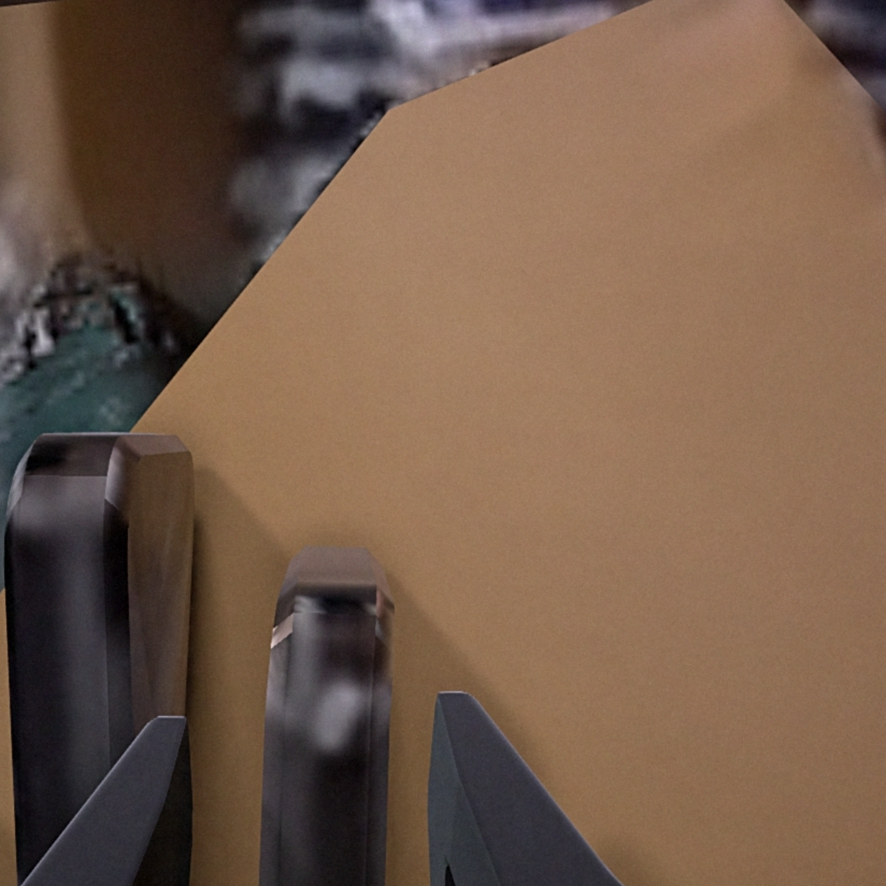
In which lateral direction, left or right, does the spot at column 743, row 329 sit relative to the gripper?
right
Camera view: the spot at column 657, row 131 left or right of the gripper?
right
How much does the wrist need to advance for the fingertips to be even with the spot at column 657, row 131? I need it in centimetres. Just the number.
8.7
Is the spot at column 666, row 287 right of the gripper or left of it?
right
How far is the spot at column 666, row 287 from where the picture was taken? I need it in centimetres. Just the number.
17.3
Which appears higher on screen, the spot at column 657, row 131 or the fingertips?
the spot at column 657, row 131
